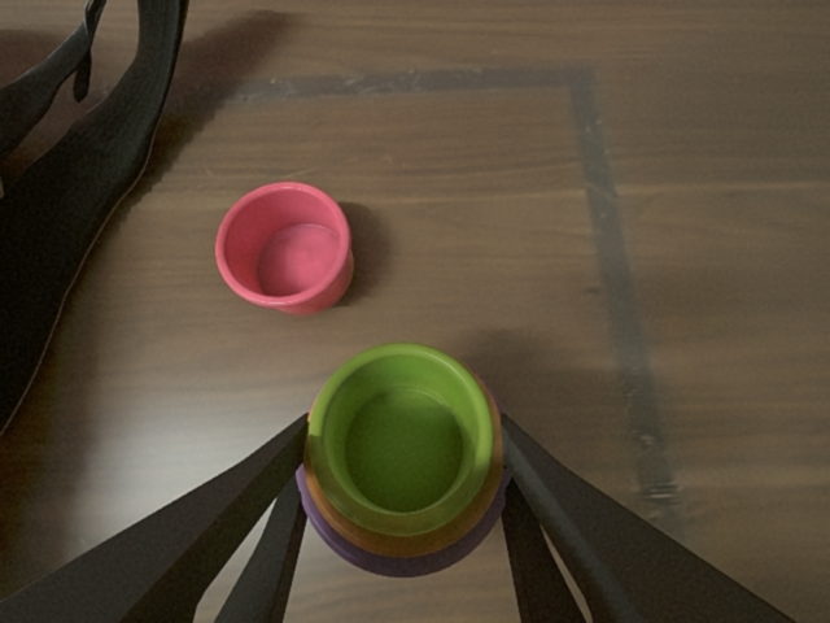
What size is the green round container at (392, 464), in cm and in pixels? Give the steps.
Real size ≈ 4.9 cm
Edge pixels: (401, 341), (401, 534)
Apparent size = 534 - 341 = 193 px
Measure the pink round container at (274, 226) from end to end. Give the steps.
Real size ≈ 6.7 cm
Edge pixels: (270, 307), (304, 184)
Apparent size = √((304 - 270)² + (307 - 184)²) = 128 px
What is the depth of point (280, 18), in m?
0.263
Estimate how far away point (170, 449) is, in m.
0.194
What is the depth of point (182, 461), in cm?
19.2
